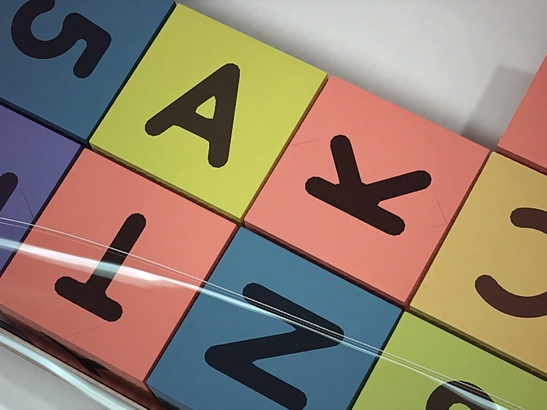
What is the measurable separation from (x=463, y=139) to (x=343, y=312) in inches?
2.30

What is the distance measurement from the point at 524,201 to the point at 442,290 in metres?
0.03

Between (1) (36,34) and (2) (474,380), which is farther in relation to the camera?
(1) (36,34)

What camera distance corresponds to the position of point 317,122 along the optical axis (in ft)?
1.25

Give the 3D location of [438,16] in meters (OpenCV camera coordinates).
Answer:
(0.053, -0.061, 0.445)

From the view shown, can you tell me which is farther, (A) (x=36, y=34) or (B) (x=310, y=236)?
(A) (x=36, y=34)

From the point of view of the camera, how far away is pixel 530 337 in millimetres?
355

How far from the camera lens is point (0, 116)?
1.283ft

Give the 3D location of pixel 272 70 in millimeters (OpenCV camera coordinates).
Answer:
(0, -38, 388)

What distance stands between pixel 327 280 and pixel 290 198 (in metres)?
0.03

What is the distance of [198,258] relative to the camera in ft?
1.22

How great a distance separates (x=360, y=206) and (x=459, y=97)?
8.0 cm

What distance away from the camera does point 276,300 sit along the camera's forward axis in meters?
0.36

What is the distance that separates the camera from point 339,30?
447mm

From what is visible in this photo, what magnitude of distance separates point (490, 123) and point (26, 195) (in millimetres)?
146

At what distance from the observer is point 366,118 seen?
38.1cm

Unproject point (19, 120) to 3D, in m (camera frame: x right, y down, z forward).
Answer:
(-0.071, -0.024, 0.390)

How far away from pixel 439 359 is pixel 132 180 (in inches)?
3.82

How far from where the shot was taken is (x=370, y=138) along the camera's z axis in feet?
1.24

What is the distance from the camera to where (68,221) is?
0.38 m
